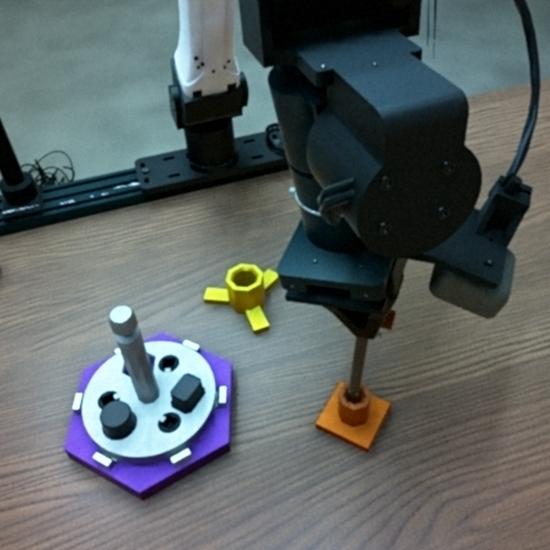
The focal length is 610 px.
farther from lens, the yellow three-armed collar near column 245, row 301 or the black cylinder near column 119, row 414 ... the yellow three-armed collar
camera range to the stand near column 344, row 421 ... 53 cm
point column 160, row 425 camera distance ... 51 cm
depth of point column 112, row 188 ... 77 cm
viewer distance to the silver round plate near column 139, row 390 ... 51 cm
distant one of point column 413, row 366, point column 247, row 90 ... point column 247, row 90
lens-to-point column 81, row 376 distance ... 59 cm
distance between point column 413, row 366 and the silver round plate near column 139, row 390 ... 25 cm
